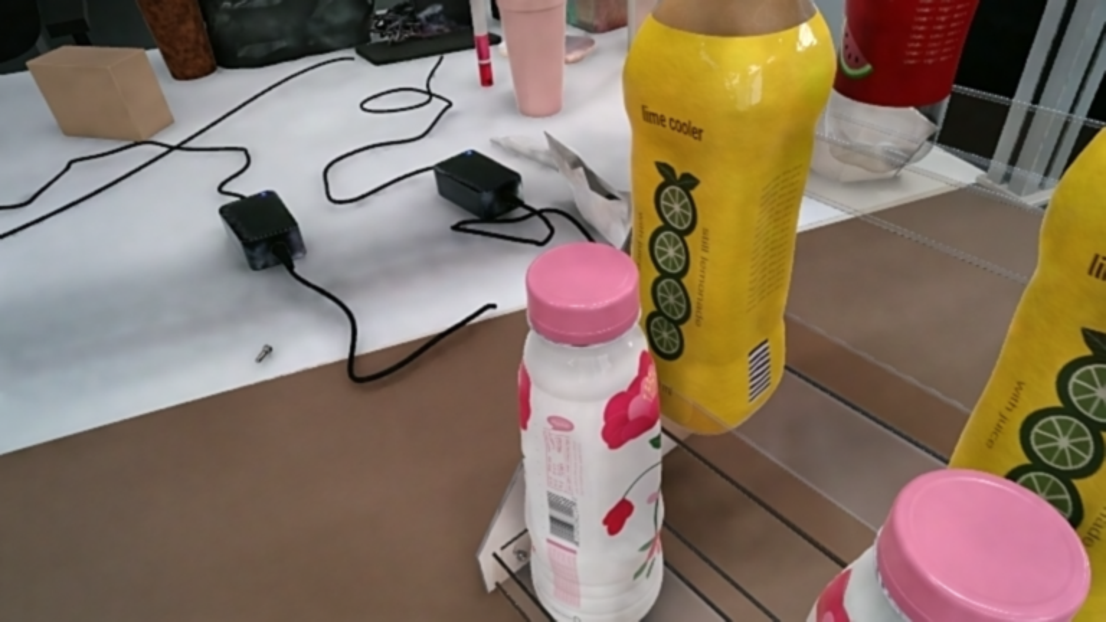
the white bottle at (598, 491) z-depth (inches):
11
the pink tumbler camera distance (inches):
30
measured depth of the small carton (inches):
33
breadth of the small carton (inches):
6
